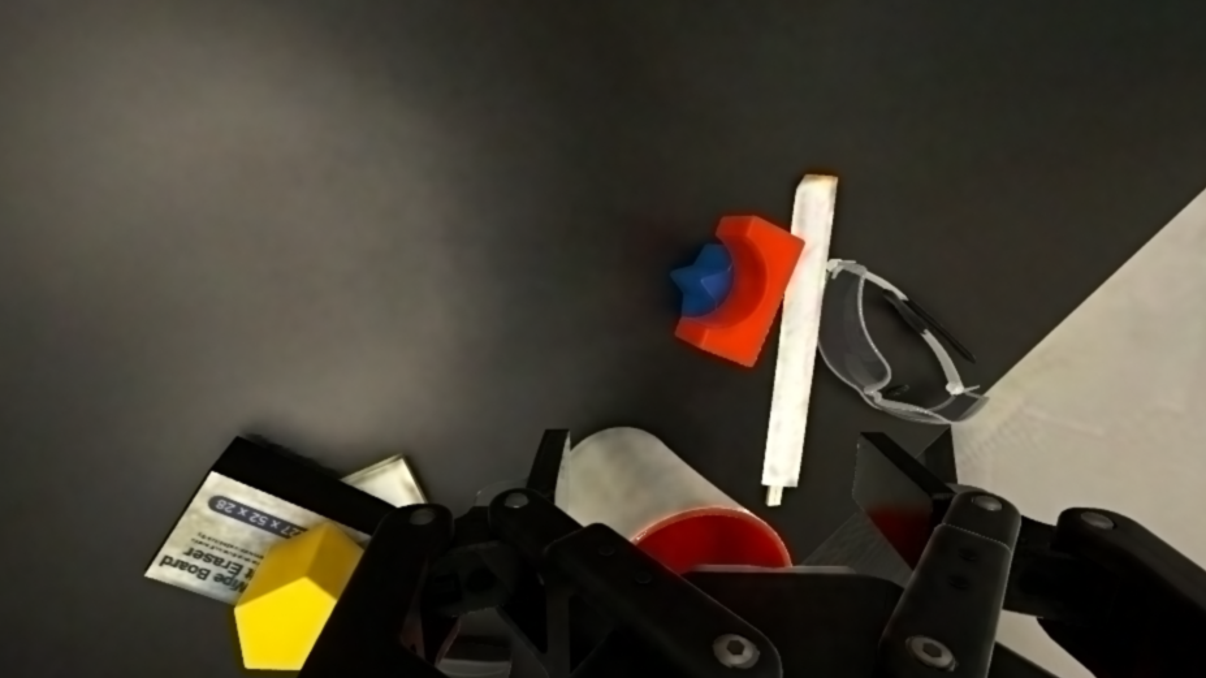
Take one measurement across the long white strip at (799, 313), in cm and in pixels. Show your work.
Real size ~ 20.1 cm
Endpoints: (776, 504), (817, 175)
Size in the image = sqrt((817 - 776)**2 + (504 - 175)**2) = 332 px
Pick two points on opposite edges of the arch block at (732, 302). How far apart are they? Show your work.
Real size ~ 6.0 cm
Endpoints: (711, 352), (767, 221)
Size in the image = sqrt((767 - 711)**2 + (352 - 221)**2) = 142 px
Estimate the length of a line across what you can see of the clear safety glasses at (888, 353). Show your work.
Real size ~ 6.5 cm
Endpoints: (857, 390), (926, 311)
Size in the image = sqrt((926 - 857)**2 + (390 - 311)**2) = 105 px
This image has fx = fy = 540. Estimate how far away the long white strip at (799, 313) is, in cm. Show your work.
Distance = focal length * real size / size in the image = 540 * 20.1 / 332 = 32.7 cm
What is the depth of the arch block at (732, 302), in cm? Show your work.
Distance = focal length * real size / size in the image = 540 * 6.0 / 142 = 22.8 cm
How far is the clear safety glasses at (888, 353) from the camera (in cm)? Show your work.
Distance = focal length * real size / size in the image = 540 * 6.5 / 105 = 33.4 cm
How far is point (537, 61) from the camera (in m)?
0.253
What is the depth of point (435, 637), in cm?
10.6
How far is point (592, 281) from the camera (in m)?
0.282
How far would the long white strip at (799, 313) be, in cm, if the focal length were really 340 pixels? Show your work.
Distance = focal length * real size / size in the image = 340 * 20.1 / 332 = 20.6 cm
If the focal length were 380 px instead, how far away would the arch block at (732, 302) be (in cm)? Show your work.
Distance = focal length * real size / size in the image = 380 * 6.0 / 142 = 16.1 cm
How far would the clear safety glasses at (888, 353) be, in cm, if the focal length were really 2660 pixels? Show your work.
Distance = focal length * real size / size in the image = 2660 * 6.5 / 105 = 164.7 cm
